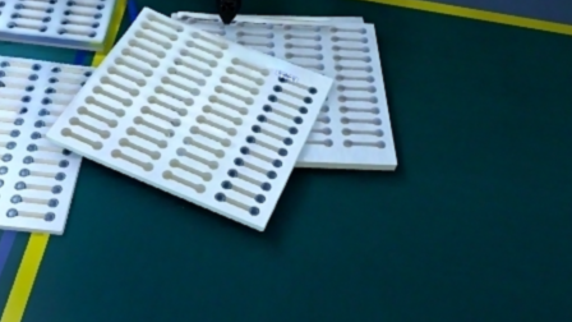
How wide should I open the fingers to get around the slotted tray @ (102, 122) in cm?
About 24.2 cm.
